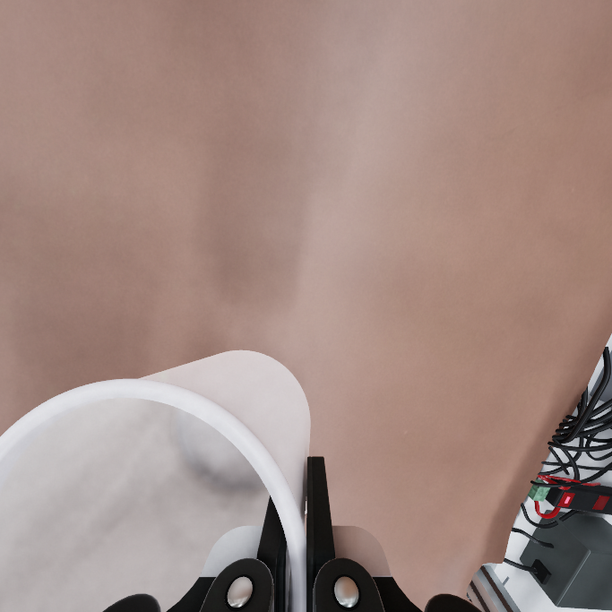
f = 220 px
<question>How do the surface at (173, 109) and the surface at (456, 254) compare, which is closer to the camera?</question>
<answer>The surface at (173, 109)</answer>
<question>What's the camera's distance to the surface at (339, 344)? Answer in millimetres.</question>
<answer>263 millimetres</answer>
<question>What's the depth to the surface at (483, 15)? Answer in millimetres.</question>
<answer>206 millimetres</answer>
